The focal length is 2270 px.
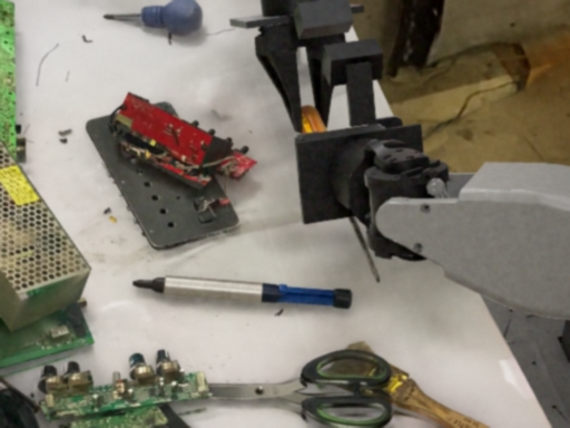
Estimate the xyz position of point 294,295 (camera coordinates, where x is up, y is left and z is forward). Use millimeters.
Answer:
(-70, -8, 1943)

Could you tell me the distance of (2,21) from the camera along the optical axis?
6.992 ft

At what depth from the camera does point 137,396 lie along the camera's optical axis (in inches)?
73.01

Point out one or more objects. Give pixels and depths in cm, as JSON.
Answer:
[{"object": "red circuit board assembly", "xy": [148, 126], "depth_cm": 203.0}, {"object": "narrow green board", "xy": [53, 385], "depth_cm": 184.5}, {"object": "blue stubby screwdriver", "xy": [190, 13], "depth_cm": 216.4}, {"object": "small red circuit board", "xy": [239, 171], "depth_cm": 203.2}]

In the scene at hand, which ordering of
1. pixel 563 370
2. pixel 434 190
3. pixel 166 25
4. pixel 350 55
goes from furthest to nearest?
pixel 563 370 → pixel 166 25 → pixel 350 55 → pixel 434 190

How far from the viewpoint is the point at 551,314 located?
1.614 metres

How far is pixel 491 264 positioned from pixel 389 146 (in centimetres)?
14.5

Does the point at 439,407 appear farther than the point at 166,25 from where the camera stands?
No

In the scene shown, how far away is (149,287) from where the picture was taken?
1.942m

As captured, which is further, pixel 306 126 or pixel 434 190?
pixel 306 126

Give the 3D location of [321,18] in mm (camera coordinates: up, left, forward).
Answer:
(157, -29, 1828)

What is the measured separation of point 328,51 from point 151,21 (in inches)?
17.86

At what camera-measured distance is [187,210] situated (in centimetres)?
201.2

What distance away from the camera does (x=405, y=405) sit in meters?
1.867

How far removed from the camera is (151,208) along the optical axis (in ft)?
6.597

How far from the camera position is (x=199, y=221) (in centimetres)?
200.1

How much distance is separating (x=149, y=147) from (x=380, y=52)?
1.179 feet

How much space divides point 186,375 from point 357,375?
142mm
